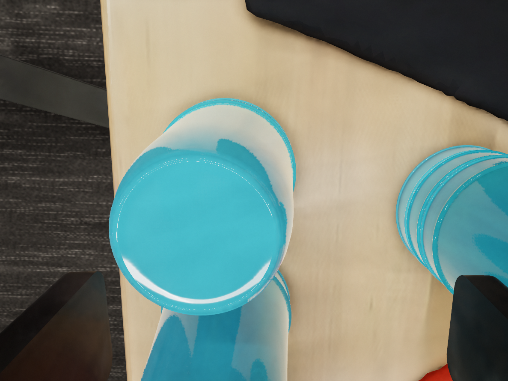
**Question:** Figure out the distance from the fingertips to the light blue cup at (237, 221).
A: 42 millimeters
B: 65 millimeters
C: 100 millimeters
**Answer:** A

**Question:** Figure out the distance from the fingertips to point (292, 65).
A: 979 millimeters
B: 167 millimeters
C: 302 millimeters
D: 544 millimeters
**Answer:** B

**Question:** Figure out the distance from the fingertips to point (262, 104).
A: 90 millimeters
B: 162 millimeters
C: 290 millimeters
**Answer:** B

